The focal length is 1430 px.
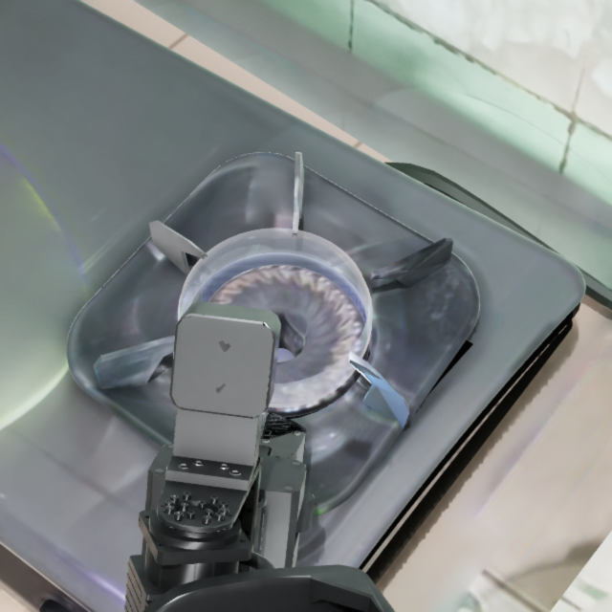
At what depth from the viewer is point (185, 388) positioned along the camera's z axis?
0.663 m

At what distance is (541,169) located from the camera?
1.122 m

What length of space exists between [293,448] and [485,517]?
0.296 meters

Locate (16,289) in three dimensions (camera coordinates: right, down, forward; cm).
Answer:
(-19.7, -1.1, 97.4)

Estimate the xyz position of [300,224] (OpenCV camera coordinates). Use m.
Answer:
(-0.004, -0.057, 0.999)

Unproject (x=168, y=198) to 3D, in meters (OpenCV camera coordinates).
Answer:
(-0.098, -0.077, 1.024)

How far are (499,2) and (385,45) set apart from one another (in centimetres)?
14.2

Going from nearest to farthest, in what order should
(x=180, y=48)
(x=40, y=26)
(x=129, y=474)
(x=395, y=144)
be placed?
(x=129, y=474)
(x=40, y=26)
(x=395, y=144)
(x=180, y=48)

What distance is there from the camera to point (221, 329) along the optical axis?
0.656 metres

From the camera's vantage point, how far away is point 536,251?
3.326 feet

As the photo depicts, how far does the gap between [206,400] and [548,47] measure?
1.568 ft

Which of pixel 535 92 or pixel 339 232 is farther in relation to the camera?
pixel 535 92

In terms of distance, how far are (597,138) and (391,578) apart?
35.6 centimetres

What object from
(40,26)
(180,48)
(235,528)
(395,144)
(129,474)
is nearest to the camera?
(235,528)

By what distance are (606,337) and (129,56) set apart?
0.441 m

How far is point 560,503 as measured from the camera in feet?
3.527

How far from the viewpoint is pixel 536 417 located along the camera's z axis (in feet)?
3.657

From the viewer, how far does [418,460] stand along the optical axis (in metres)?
0.902

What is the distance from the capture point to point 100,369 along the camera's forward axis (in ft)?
2.952

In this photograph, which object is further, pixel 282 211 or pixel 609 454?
pixel 609 454

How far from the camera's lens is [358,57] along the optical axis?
3.871 ft

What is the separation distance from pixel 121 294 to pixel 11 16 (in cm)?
30.5

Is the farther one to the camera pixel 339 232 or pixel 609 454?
pixel 609 454
